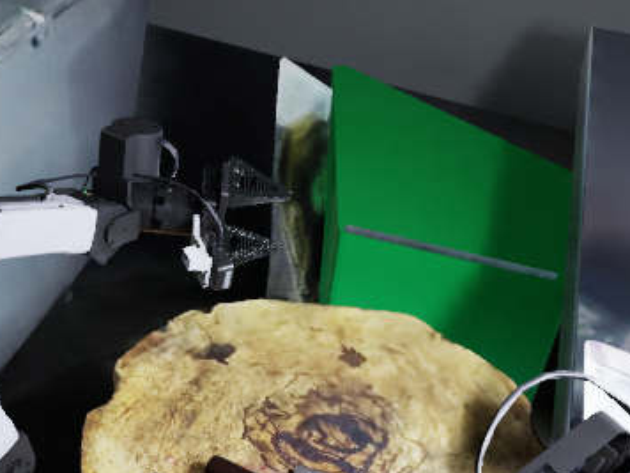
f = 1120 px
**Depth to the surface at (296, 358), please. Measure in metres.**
1.67 m

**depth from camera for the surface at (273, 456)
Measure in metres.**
1.48 m

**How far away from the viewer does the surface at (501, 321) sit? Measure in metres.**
2.90 m

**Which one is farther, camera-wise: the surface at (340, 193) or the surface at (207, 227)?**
The surface at (340, 193)

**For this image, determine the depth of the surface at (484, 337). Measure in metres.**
2.93 m

